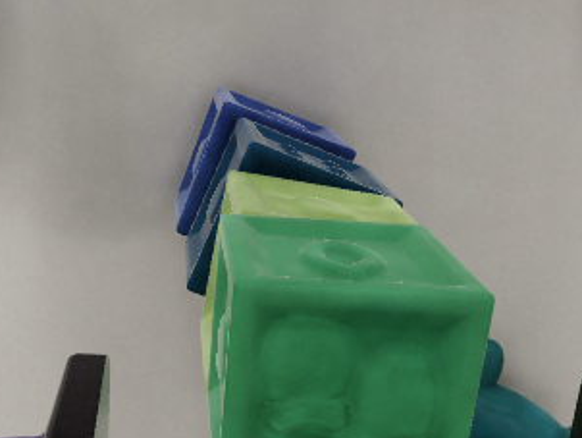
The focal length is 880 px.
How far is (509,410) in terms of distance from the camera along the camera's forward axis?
15.53 inches

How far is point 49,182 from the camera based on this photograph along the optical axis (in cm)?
38.1

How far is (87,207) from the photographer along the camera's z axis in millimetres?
385

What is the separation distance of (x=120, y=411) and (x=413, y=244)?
238 mm

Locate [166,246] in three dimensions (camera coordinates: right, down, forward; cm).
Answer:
(-5.6, 1.2, 39.4)

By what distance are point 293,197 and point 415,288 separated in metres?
0.093

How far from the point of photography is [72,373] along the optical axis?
140 mm

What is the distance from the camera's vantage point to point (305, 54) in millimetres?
381

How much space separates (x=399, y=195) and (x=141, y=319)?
0.425 ft

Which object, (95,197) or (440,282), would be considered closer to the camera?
(440,282)

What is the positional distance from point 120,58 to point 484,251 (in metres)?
0.184

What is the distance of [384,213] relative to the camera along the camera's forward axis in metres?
0.268

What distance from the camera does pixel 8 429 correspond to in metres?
0.407

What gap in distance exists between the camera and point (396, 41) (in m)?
0.385

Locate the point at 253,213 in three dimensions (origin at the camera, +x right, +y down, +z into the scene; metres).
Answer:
(-0.010, -0.001, 0.230)
